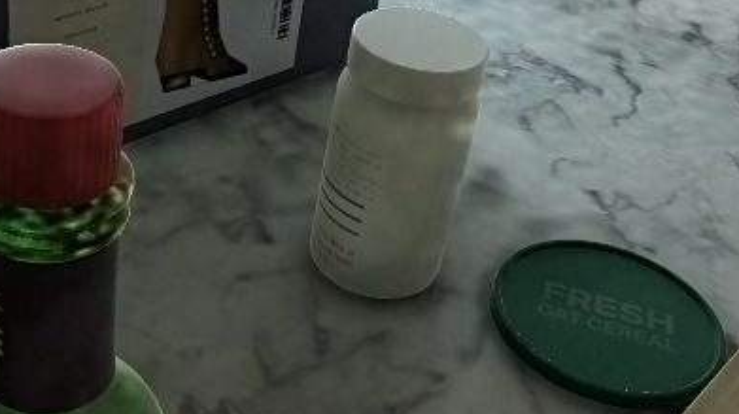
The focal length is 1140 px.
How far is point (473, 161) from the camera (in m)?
0.501
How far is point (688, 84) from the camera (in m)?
0.587
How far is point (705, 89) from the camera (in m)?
0.584
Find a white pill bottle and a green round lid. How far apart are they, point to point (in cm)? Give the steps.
White pill bottle: pixel (411, 212), depth ≈ 39.1 cm
Green round lid: pixel (632, 354), depth ≈ 40.0 cm
Gap across the image ≈ 9.4 cm
Depth gap = 40.0 − 39.1 = 0.9 cm
Straight-line distance = √(gap across the image² + depth gap²) = √(9.4² + 0.9²) = 9.4 cm
